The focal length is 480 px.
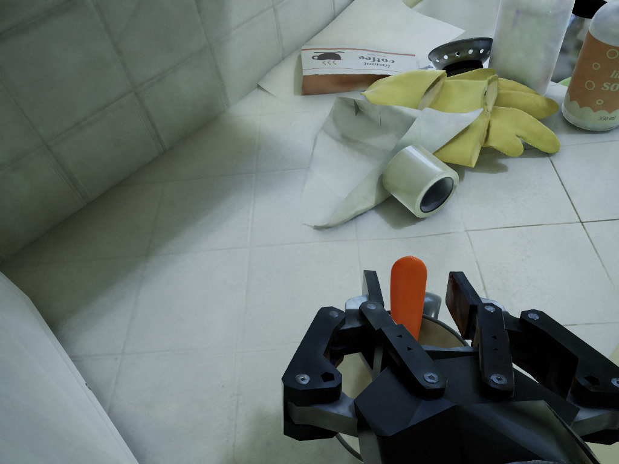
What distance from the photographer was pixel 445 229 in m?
0.48

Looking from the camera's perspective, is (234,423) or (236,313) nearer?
(234,423)

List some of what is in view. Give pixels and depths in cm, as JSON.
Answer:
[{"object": "orange spoon", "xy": [405, 309], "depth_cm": 30.7}, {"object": "flat instant coffee carton", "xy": [326, 55], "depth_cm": 64.9}, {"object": "paper towel", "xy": [345, 161], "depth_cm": 55.3}]

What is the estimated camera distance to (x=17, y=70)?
17.18 inches

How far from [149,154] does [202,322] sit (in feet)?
0.82

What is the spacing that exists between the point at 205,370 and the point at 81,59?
1.061 ft

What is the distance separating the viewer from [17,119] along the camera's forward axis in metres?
0.46

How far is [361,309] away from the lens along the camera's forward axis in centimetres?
23.1

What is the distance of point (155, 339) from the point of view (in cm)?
43.7

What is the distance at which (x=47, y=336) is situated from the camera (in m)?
0.39

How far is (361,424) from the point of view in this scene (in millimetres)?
177

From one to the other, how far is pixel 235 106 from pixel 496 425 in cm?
57.4

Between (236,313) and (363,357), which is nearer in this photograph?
(363,357)

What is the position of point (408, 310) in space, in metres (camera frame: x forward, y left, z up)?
(0.307, -0.063, -0.050)

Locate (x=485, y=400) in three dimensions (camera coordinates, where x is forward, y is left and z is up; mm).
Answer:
(179, -65, -63)

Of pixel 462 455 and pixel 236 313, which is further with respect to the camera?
pixel 236 313

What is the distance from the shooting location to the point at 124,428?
390 mm

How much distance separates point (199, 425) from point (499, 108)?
43.4 cm
